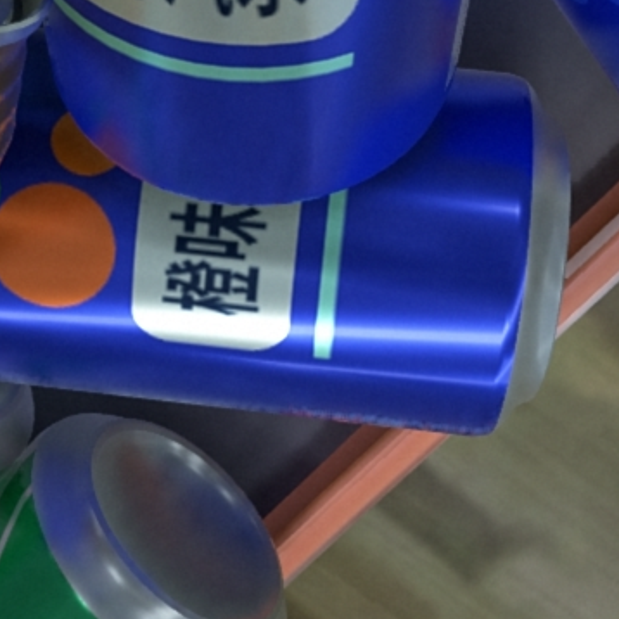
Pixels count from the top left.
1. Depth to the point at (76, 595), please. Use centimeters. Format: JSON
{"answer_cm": 22.9}
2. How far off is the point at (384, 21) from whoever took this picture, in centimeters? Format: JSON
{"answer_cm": 16.1}
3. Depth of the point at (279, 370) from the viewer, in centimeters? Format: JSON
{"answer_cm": 21.2}
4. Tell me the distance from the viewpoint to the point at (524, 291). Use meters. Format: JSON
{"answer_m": 0.202}
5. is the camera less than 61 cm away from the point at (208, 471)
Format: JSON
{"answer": true}
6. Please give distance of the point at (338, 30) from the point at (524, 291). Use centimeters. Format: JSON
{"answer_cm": 6.3}
